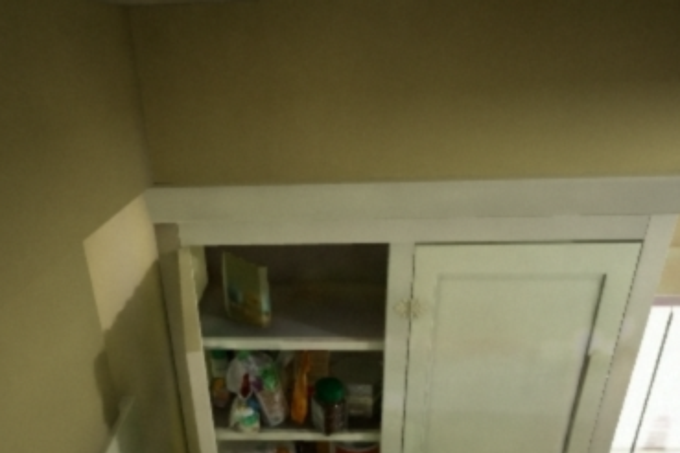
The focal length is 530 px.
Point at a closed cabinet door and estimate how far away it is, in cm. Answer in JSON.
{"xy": [526, 306], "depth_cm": 103.0}
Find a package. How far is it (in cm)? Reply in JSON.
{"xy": [242, 290], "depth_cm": 116.4}
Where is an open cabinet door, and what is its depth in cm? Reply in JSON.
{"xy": [194, 358], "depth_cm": 68.0}
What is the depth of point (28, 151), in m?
0.57
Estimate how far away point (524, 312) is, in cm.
103.5
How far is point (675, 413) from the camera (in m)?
1.50
